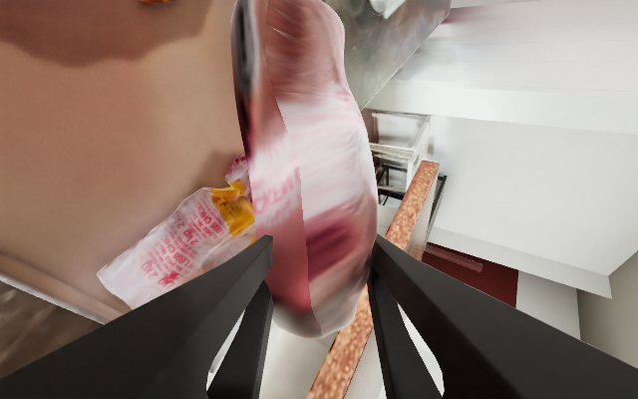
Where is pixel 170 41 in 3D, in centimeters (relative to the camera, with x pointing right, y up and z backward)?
(-15.9, 17.0, -27.5)

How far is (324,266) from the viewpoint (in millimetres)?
77

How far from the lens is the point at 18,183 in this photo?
0.677ft

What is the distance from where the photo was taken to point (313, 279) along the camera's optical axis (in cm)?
7.9

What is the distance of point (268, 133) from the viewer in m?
0.091

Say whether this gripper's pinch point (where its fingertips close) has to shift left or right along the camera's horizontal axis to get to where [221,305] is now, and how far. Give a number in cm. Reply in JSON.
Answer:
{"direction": "left", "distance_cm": 1.9}

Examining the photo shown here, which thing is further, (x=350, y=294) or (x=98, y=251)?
(x=98, y=251)

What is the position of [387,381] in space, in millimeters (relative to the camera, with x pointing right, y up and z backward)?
(20, -53, -75)

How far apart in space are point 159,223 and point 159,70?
175 millimetres

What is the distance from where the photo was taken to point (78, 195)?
0.241 m

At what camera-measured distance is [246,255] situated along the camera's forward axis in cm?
7.1

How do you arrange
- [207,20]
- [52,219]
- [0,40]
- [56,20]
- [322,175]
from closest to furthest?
[322,175], [0,40], [56,20], [52,219], [207,20]

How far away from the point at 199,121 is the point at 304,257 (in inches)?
12.17

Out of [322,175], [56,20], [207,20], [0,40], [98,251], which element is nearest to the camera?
[322,175]

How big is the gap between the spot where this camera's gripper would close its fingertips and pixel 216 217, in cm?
26.9

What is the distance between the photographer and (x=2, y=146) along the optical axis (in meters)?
0.195

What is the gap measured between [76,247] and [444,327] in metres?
0.331

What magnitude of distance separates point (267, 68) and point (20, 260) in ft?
0.949

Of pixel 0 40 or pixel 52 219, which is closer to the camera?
pixel 0 40

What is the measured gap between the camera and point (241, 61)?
0.084 meters

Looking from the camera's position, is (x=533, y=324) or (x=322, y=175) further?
(x=322, y=175)

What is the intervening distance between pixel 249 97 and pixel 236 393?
0.288 ft

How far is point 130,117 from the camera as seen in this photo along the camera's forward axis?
0.854ft

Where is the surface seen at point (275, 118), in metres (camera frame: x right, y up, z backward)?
(-0.015, 0.029, -0.091)

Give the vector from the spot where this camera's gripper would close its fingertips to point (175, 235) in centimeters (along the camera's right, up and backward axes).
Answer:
(-17.1, -2.5, -20.0)

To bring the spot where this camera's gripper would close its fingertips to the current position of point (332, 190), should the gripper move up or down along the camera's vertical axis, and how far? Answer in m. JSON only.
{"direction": "up", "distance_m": 0.021}

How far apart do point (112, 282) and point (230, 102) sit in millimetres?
255
